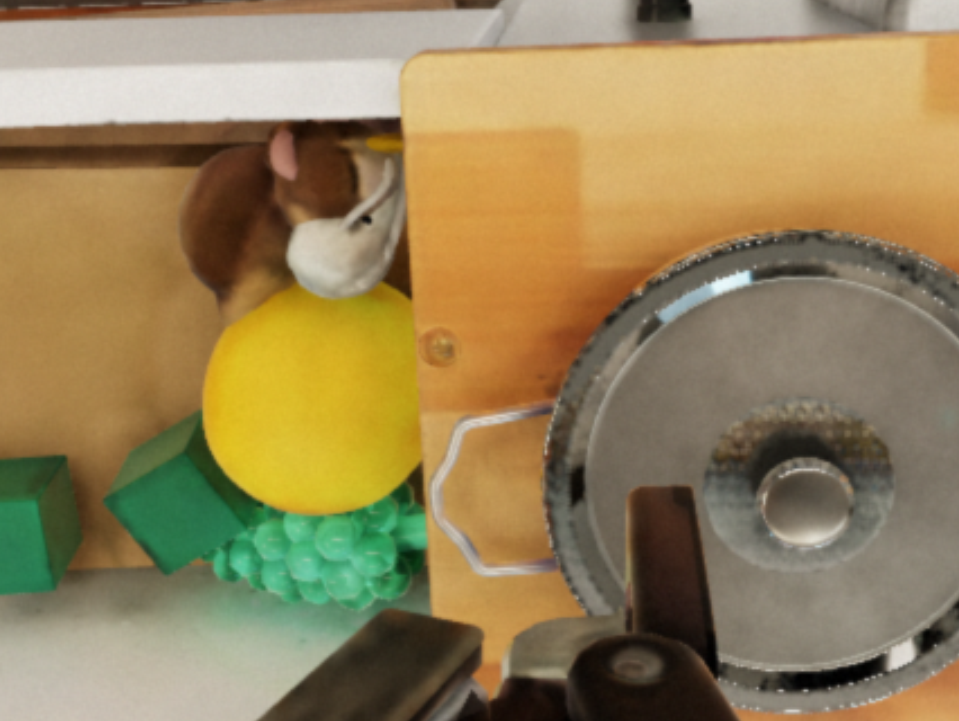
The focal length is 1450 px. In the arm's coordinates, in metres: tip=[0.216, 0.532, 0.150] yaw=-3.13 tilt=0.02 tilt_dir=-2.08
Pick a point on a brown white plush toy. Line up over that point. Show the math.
Brown white plush toy: at (343, 219)
Where the gripper would land: (753, 296)
Error right in the picture ≈ -0.089 m
Error up in the picture ≈ 0.000 m
Picture right, in the arm's axes = (cos(yaw), sin(yaw)) = (cos(-3.13), sin(-3.13)) = (-1.000, -0.012)
Picture up, in the arm's axes = (-sin(yaw), cos(yaw)) = (0.012, -1.000)
Move = error right × picture right + error up × picture up = -0.089 × (-1.000, -0.012) + 0.000 × (0.012, -1.000) = (0.089, 0.001) m
Goal = tip + move = (0.216, 0.532) + (0.089, 0.001) = (0.305, 0.533) m
Distance to move = √(0.089² + 0.001²) = 0.089 m
Lined up before the move (within 0.02 m)? 0.089 ≥ 0.02, so no
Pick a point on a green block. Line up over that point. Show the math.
Green block: at (28, 550)
Where the gripper would land: (753, 296)
Error right in the picture ≈ -0.186 m
Error up in the picture ≈ -0.104 m
Picture right, in the arm's axes = (cos(yaw), sin(yaw)) = (cos(-3.13), sin(-3.13)) = (-1.000, -0.012)
Picture up, in the arm's axes = (-sin(yaw), cos(yaw)) = (0.012, -1.000)
Move = error right × picture right + error up × picture up = -0.186 × (-1.000, -0.012) + (-0.104) × (0.012, -1.000) = (0.185, 0.106) m
Goal = tip + move = (0.216, 0.532) + (0.185, 0.106) = (0.401, 0.638) m
Distance to move = √(0.185² + 0.106²) = 0.213 m
Lined up before the move (within 0.02 m)? 0.213 ≥ 0.02, so no
